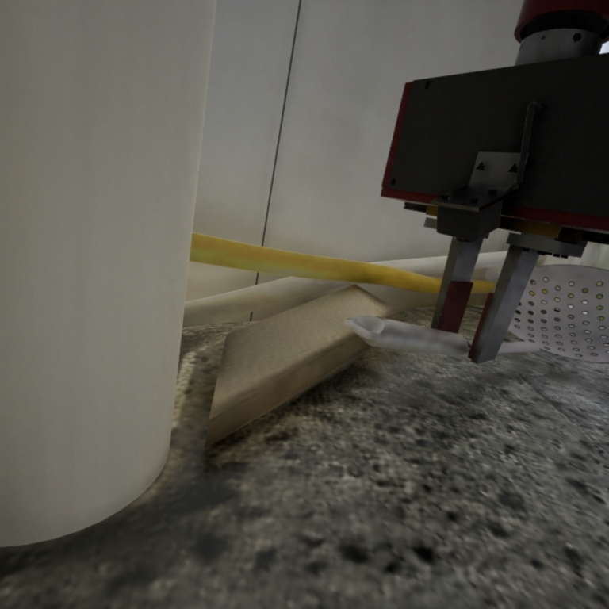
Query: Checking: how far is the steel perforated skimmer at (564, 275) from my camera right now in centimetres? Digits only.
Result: 38.8
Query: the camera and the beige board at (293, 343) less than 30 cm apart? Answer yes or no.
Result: Yes.
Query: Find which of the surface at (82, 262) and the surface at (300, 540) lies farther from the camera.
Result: surface at (300, 540)
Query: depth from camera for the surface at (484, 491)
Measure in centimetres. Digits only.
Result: 15.1
